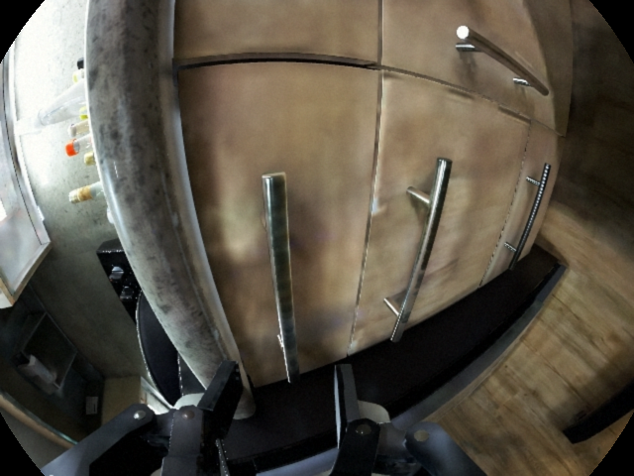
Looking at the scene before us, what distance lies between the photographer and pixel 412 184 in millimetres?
198

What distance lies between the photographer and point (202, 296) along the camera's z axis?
136mm

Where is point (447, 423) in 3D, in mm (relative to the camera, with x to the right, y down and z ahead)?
(735, 1048, 995)

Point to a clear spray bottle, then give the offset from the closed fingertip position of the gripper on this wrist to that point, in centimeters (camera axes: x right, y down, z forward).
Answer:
[74, 105], offset (-29.9, -24.0, 6.6)

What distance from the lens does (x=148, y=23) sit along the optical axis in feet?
0.185

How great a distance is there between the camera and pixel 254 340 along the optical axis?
0.214m

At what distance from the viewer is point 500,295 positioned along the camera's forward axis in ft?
1.288

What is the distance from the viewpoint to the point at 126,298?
54.3 cm

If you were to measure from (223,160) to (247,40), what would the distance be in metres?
0.070

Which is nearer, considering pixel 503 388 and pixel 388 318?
pixel 388 318

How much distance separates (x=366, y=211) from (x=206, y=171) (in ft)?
0.396

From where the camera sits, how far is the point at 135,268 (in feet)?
0.343

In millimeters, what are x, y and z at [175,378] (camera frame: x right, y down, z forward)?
(-232, 230, 318)

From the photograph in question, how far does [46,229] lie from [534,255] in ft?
4.875

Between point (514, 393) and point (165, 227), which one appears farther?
point (514, 393)

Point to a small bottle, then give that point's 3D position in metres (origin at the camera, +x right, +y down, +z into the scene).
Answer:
(92, 193), at (-0.460, -0.090, 0.359)

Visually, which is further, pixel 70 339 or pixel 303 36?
pixel 70 339

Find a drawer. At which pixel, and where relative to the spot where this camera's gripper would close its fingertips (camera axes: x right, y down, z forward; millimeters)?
(455, 167), offset (150, -137, 98)

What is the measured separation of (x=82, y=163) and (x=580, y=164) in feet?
4.473

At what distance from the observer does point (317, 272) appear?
203 mm
